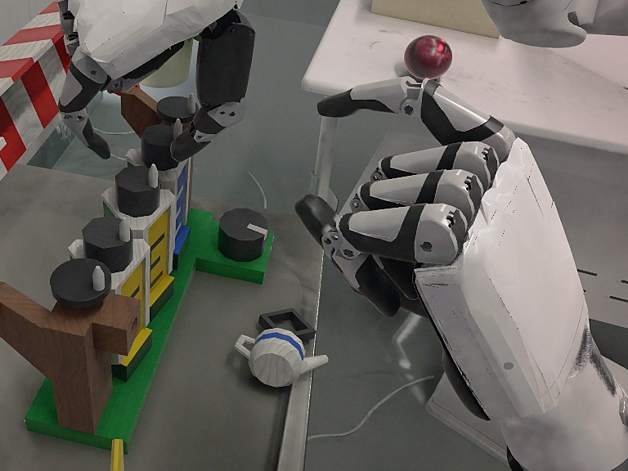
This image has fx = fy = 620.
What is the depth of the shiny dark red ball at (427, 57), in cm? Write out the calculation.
Actual span ≈ 7.0 cm
Opposite edges: (404, 57), (451, 57)
Apparent span = 451 - 404 = 47 px
Depth = focal length * actual span / apparent span = 620 * 7.0 / 47 = 92.3 cm
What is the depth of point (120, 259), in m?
0.37
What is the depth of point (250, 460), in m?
0.42
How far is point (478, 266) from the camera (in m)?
0.20
